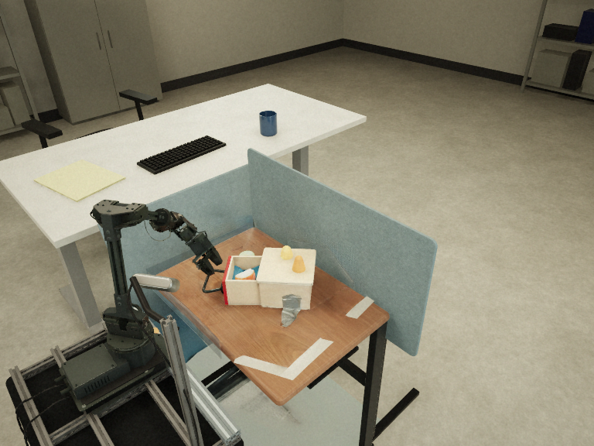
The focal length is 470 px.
Straight-line distance, the mug seen at 266,122 to the spot at pixel 115,179: 0.68 m.
Straight-line distance, the computer keyboard seen at 210,143 to the spot at pixel 502,344: 1.52 m.
Straight-line distance, the wooden drawer box seen at 279,294 to the spot at pixel 349,285: 0.23 m.
Straight-line distance, the spot at pixel 464,402 to the spot at pixel 417,260: 0.95 m.
Straight-line distance, the spot at pixel 111,416 to the spot at pixel 68,232: 0.68 m.
From the lens, the wooden drawer box seen at 279,294 is about 1.24 m away.
The depth at the spot at pixel 417,260 is 1.11 m.
